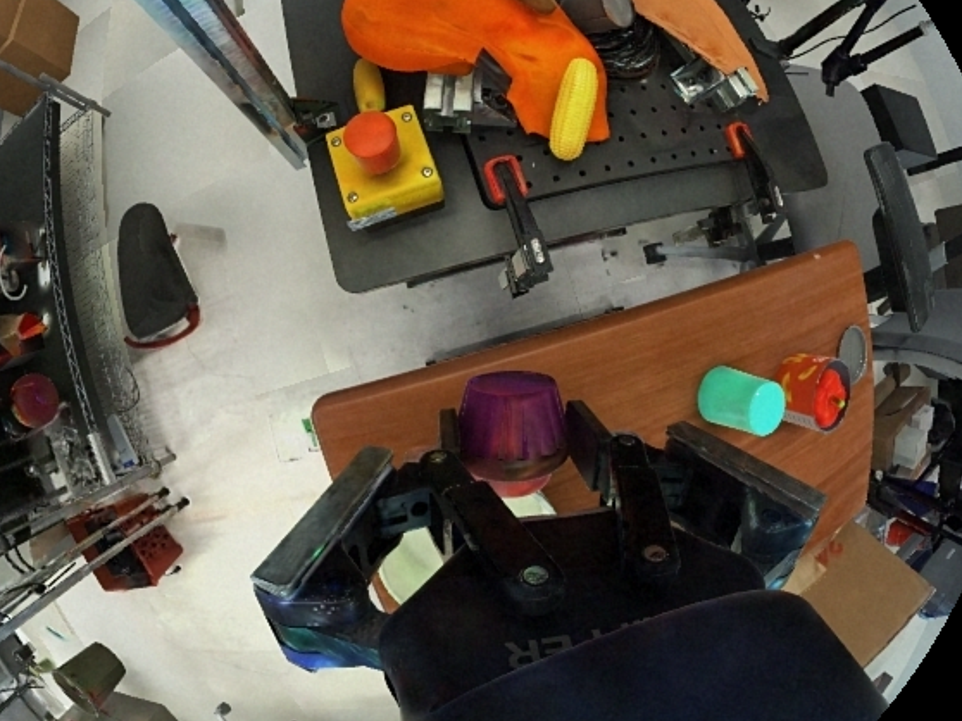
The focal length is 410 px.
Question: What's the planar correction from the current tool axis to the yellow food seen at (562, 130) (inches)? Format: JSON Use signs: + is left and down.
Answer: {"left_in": -2.8, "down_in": -6.6}

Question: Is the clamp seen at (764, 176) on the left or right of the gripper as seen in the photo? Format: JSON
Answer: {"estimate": "right"}

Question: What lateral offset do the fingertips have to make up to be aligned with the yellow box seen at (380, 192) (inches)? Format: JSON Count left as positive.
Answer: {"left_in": 2.8}

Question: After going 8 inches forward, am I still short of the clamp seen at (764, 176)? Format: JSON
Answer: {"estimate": false}

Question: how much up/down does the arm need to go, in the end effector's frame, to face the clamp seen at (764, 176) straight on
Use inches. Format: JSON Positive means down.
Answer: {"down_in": -6.2}

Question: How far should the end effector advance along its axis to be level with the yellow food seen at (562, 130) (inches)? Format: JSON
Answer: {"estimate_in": 6.4}

